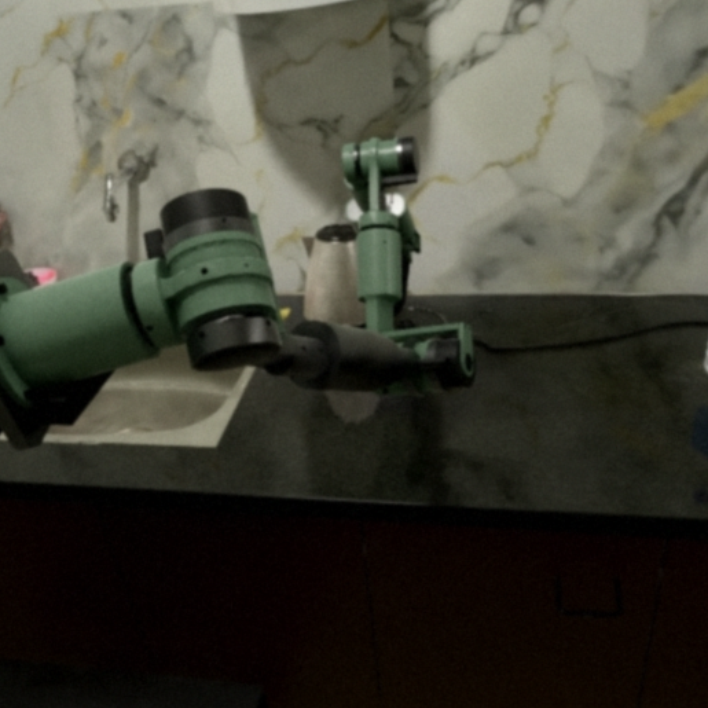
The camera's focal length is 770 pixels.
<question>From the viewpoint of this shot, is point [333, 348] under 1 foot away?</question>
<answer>No.</answer>
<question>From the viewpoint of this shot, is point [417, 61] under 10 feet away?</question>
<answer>Yes.</answer>
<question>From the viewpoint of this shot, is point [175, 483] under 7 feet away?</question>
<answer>Yes.</answer>
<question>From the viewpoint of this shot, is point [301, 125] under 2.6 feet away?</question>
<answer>No.</answer>
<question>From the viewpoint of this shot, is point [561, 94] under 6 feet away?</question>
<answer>Yes.</answer>
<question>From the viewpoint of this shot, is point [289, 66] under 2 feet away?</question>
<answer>No.</answer>
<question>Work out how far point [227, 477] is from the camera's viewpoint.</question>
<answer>About 3.9 feet.</answer>
